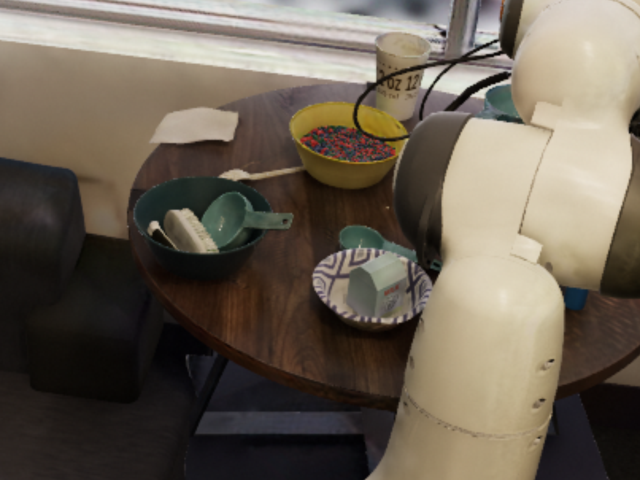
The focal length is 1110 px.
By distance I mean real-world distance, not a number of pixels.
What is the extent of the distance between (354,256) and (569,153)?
66.0cm

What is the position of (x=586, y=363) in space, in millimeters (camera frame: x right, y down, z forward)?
(324, 149, 1344)

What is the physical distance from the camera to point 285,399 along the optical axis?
1869 mm

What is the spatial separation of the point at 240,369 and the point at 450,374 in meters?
1.191

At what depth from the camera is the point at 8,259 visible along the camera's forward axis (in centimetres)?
204.0

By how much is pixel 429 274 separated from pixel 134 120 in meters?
1.141

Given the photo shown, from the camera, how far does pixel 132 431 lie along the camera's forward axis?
208.9 centimetres

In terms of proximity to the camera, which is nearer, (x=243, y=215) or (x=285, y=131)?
(x=243, y=215)

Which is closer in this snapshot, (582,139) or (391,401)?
(582,139)

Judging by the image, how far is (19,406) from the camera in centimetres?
212.1

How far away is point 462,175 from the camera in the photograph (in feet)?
2.612

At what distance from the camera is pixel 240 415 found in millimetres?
1823

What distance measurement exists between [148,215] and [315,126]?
347 mm

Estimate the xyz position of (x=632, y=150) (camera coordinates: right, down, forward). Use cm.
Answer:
(22.5, -6.5, 79.0)

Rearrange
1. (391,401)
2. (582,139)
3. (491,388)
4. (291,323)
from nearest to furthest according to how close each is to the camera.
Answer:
1. (491,388)
2. (582,139)
3. (391,401)
4. (291,323)

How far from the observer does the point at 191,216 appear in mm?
1455

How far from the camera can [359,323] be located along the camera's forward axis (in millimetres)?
1346

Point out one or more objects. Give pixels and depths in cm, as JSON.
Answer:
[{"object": "beige square sheet", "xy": [216, 123], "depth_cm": 172.9}, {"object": "yellow bowl", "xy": [326, 116], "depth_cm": 168.8}]
